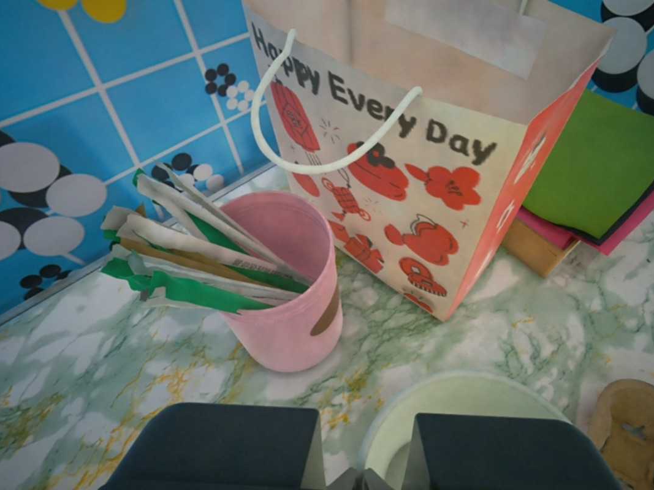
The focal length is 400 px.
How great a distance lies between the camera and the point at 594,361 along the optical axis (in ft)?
1.25

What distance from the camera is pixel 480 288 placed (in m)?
0.43

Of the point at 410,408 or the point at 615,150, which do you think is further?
the point at 615,150

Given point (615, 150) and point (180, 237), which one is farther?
point (615, 150)

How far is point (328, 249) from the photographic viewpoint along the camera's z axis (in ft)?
1.12

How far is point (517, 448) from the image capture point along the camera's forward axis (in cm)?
4.1

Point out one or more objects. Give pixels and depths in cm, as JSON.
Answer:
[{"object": "white wrapped straw", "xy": [174, 210], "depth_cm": 27.2}, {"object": "green wrapped straw", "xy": [237, 301], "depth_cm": 26.8}, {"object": "pink sheet", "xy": [616, 238], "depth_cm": 38.2}]

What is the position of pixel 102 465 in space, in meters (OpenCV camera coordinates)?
(-0.200, 0.198, 0.371)

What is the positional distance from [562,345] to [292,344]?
0.28 m

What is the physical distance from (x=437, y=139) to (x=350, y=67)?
0.208 feet

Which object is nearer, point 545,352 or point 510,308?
point 545,352

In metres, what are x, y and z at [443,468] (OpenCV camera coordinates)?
(0.012, 0.022, 0.040)

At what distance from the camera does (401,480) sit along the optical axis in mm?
224

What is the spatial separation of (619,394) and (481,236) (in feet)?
0.67

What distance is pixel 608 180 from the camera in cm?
41.4

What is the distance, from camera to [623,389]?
0.33 m

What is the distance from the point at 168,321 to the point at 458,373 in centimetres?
36.1

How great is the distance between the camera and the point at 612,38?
0.736 feet
